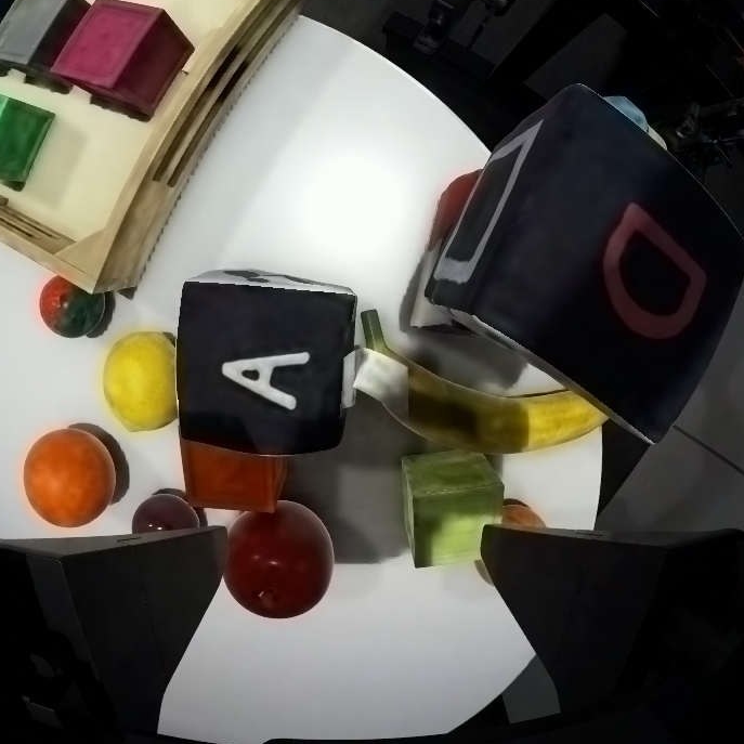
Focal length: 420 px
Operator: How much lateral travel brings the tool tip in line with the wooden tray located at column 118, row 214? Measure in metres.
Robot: My estimate is 0.118 metres left.
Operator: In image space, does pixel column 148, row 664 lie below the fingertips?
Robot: Yes.
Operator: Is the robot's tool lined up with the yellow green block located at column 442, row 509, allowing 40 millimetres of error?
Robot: No.
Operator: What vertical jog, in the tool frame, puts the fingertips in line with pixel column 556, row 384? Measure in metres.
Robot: The gripper's vertical error to pixel column 556, row 384, expressed in its own frame, is 0.034 metres up.
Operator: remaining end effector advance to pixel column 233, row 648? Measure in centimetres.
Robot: 20.0 centimetres from the fingertips.
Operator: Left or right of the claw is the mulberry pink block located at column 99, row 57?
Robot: That's left.
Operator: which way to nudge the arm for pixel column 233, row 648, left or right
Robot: Left, no doubt.
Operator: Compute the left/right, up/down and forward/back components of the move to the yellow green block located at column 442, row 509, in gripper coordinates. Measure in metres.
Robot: Shift 0.055 metres right, 0.036 metres down and 0.107 metres forward.
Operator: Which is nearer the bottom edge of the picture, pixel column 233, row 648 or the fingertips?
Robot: Pixel column 233, row 648 is nearer the bottom of the picture than the fingertips.
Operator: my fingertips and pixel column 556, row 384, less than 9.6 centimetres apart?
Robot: No.
